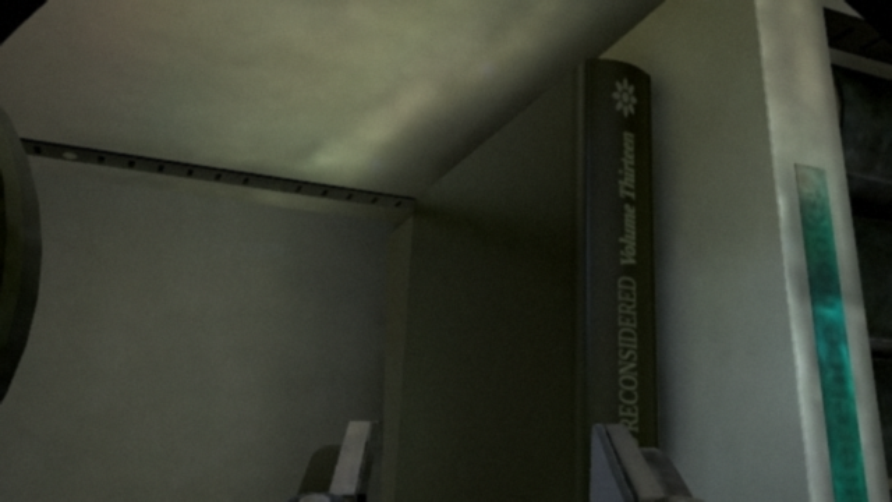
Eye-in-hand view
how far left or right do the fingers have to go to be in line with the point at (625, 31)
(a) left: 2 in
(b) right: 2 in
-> (b)
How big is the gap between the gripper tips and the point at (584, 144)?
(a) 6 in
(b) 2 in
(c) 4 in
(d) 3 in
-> (c)
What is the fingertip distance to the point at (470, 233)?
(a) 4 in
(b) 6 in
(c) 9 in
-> (b)
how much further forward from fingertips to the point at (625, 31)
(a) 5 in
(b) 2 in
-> (a)
